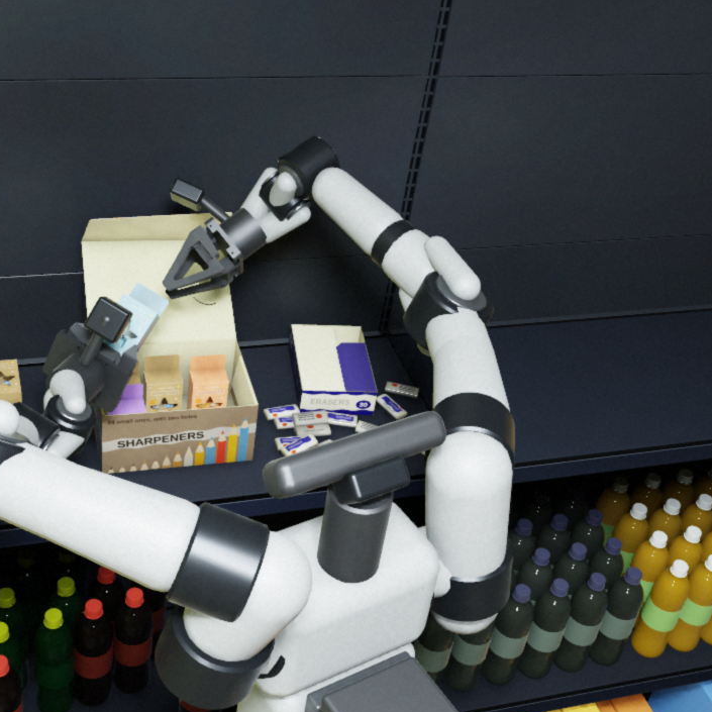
Hey, which is nearer the camera, point column 109, row 241 or point column 206, row 573? Reply in plain English. -> Point column 206, row 573.
distance camera the green drink bottle at column 51, row 704
Answer in m. No need to be exact. Reply in plain English. -> Estimated at 1.9 metres.
Point column 148, row 424 is how far from the camera, in m? No need to be exact. Reply in plain English. -> Roughly 1.5 metres from the viewpoint.
How far is point column 104, row 247 from where the picture was taken, in m? No need to be exact. Reply in plain English. -> Around 1.7 metres.
More than 1 metre between the camera and point column 617, row 74? -> Yep.
i need the depth for point column 234, row 494
Answer in m. No need to be exact. Reply in plain English. -> Around 1.6 metres.
